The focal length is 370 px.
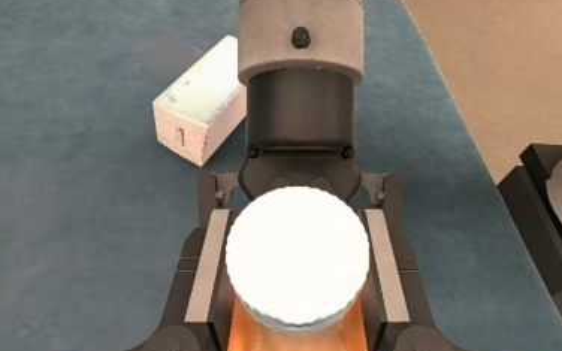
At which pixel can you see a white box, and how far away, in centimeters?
(187, 106), 34.3 centimeters

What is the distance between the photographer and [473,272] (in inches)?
12.87

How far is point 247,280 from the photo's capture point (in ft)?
0.31

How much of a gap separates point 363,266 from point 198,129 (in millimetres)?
272

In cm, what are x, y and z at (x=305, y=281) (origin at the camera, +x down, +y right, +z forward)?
(2.7, 0.7, 9.3)

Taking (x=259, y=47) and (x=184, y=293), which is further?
(x=259, y=47)

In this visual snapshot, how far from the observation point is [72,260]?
304 millimetres

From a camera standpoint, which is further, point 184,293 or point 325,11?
point 325,11

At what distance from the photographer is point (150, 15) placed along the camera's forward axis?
0.51 metres

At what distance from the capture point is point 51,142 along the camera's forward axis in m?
0.37

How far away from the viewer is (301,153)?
0.799 ft

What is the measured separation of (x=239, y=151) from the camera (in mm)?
384

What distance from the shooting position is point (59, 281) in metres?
0.29

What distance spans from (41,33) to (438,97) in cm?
50.4

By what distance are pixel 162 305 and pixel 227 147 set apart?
166mm

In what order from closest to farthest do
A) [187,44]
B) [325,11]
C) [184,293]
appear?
1. [184,293]
2. [325,11]
3. [187,44]

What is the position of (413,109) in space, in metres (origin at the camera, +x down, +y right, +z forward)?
(-0.082, 0.166, 0.449)

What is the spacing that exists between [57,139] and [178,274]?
338mm
